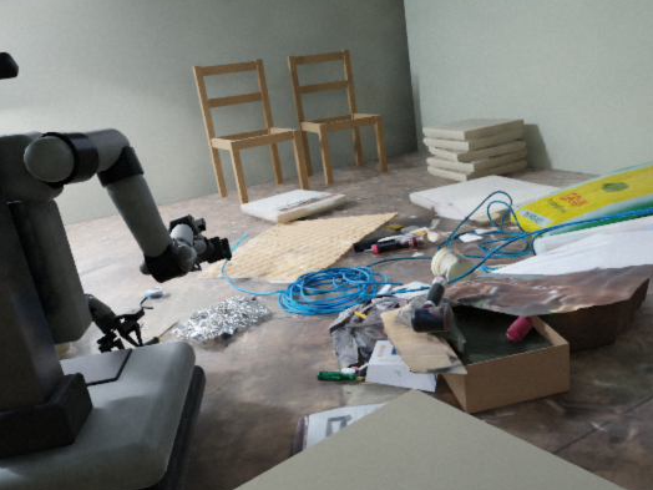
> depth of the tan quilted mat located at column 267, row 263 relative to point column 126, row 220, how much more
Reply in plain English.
Something like 1.28 metres.
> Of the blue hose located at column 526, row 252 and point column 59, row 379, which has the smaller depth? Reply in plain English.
Looks like point column 59, row 379.
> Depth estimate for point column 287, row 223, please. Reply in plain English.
3.11 metres from the camera.
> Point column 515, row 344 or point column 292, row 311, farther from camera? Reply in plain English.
Point column 292, row 311, I'd say.
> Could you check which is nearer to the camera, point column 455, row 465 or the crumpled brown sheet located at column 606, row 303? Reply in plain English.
Point column 455, row 465 is closest.
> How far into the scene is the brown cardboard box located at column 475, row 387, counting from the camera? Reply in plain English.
About 1.26 metres.
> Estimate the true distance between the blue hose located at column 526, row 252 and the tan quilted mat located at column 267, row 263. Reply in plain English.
They're about 1.10 metres apart.
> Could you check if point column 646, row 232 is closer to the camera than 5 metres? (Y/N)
Y
